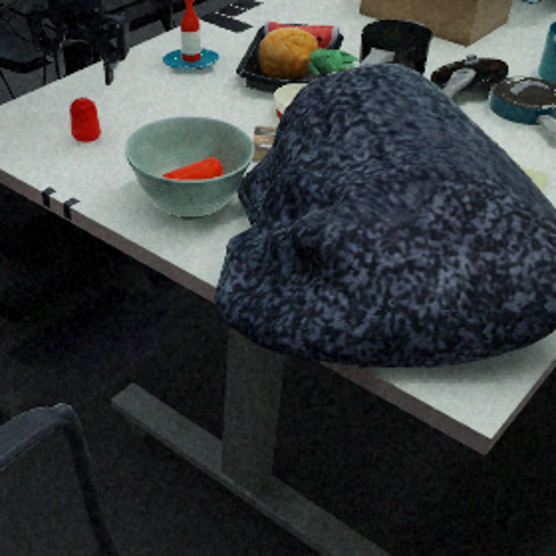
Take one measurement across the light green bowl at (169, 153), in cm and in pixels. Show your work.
Physical size ≈ 14.0 cm
Edge pixels: (133, 168), (246, 168)
Size in pixels = 246 - 133 = 113 px
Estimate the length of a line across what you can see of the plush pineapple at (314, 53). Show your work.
Physical size ≈ 15.2 cm
Edge pixels: (258, 53), (350, 53)
Size in pixels = 350 - 258 = 92 px
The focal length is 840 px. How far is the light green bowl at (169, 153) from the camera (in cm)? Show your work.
Distance from the camera = focal length × physical size / size in pixels = 840 × 14.0 / 113 = 104.1 cm
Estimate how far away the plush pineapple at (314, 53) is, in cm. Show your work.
Distance from the camera = focal length × physical size / size in pixels = 840 × 15.2 / 92 = 138.8 cm
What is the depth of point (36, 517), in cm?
166.3
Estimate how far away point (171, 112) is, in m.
1.334
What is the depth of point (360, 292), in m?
0.849
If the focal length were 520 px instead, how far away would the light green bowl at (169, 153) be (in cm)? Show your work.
Distance from the camera = focal length × physical size / size in pixels = 520 × 14.0 / 113 = 64.4 cm
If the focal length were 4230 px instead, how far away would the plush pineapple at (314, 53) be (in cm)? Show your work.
Distance from the camera = focal length × physical size / size in pixels = 4230 × 15.2 / 92 = 698.9 cm
